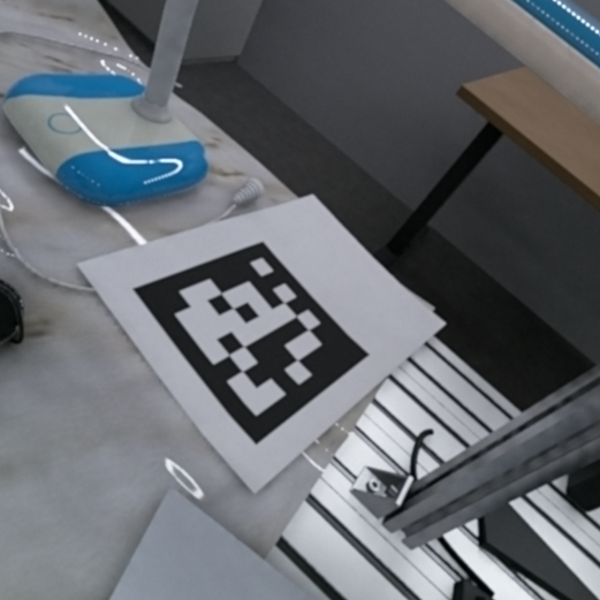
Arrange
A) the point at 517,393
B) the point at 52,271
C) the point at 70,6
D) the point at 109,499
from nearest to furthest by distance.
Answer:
1. the point at 109,499
2. the point at 52,271
3. the point at 70,6
4. the point at 517,393

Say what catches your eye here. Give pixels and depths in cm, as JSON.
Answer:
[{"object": "white paper", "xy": [227, 306], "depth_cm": 44.7}]

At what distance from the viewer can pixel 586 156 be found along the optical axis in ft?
4.526

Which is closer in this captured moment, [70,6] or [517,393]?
[70,6]

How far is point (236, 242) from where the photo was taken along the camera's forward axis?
1.646 feet

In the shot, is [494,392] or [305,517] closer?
[305,517]

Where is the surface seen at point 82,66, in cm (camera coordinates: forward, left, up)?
(57.4, 24.8, 26.6)

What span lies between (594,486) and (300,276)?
33.9cm

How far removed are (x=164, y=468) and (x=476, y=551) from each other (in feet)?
0.855

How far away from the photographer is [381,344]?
50.2 cm

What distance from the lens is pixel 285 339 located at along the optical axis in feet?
1.493

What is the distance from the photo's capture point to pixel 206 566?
294mm

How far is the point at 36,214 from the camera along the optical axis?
1.371 ft

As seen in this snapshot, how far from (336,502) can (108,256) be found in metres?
0.264

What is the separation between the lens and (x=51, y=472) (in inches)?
12.08

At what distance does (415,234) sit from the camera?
1867 millimetres

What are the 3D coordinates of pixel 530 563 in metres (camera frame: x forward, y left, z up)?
(0.422, -0.187, -0.214)

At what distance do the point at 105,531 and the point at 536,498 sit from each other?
1.264 ft
